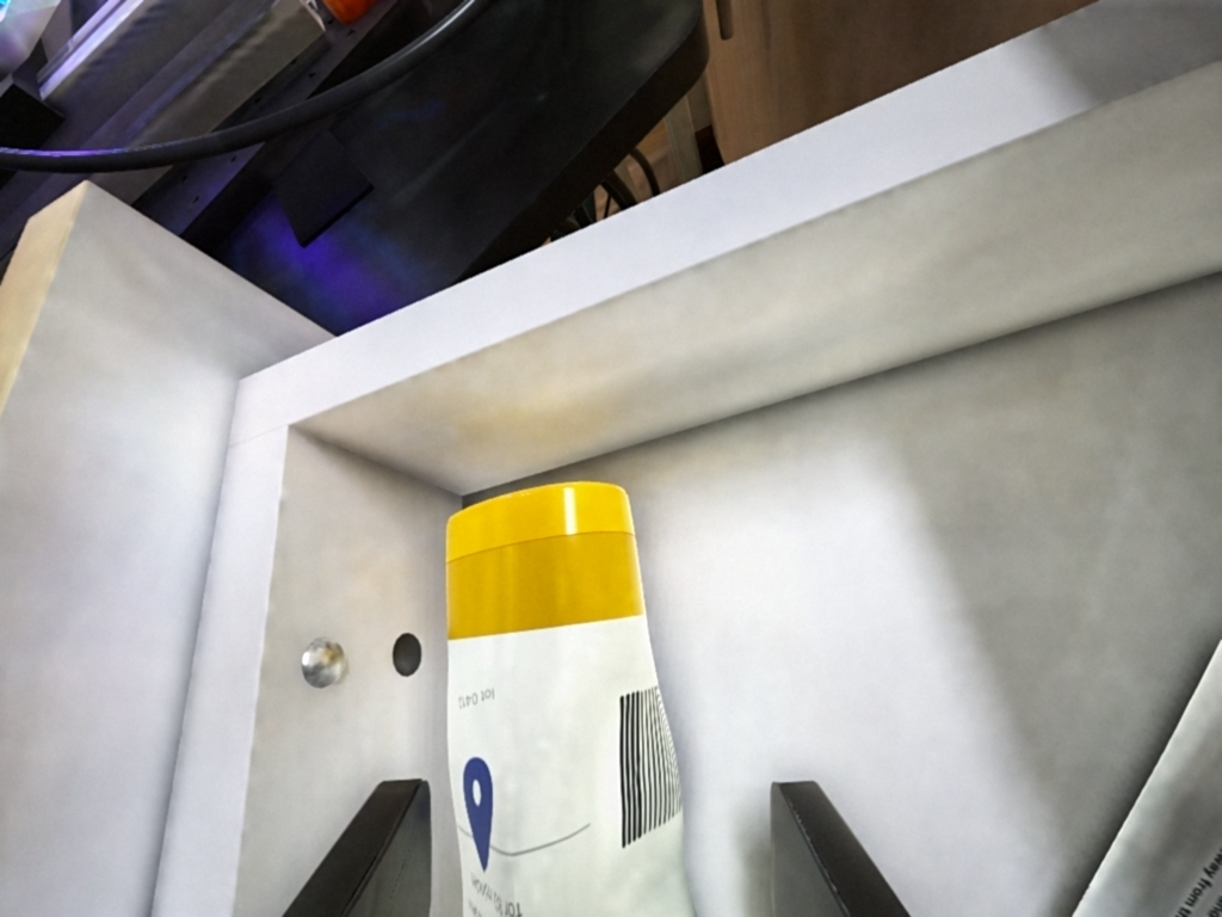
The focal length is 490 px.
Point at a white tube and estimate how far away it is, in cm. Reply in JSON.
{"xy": [516, 726], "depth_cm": 7.7}
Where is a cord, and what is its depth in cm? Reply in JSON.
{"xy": [450, 32], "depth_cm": 15.4}
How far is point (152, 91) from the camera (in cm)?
21.7
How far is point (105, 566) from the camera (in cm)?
7.6
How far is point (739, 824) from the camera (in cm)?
9.3
